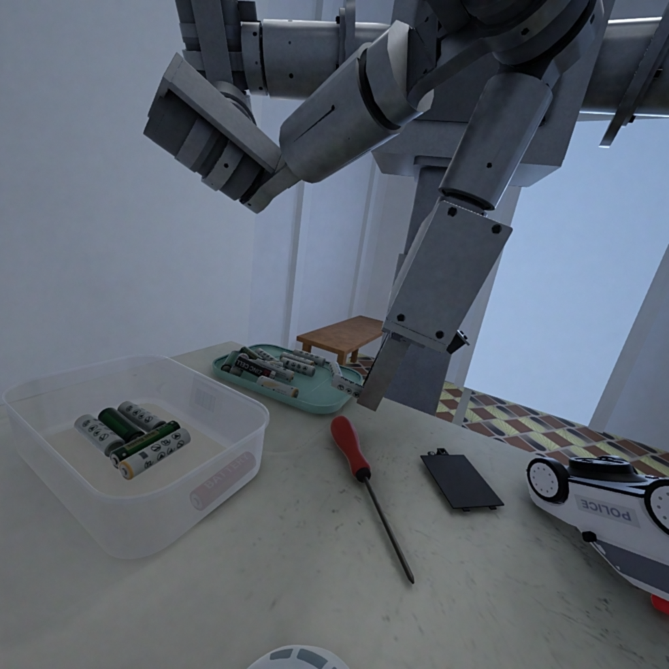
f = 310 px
> how far away is the white battery near (131, 470) from the camera in this shot
Give it in m. Answer in a sentence.
The white battery near (131, 470) lies at roughly 0.206 m from the camera.
> Kindly provide the distance between the white battery near (131, 470) and the black battery cover near (468, 487). Give it in m. Answer in a sentence.
The distance of the white battery near (131, 470) from the black battery cover near (468, 487) is about 0.248 m.
> Is it point (539, 502) or point (317, 36) that's farther from the camera? Answer in a sentence.
From the camera's viewpoint, the farther of point (539, 502) and point (317, 36) is point (317, 36).
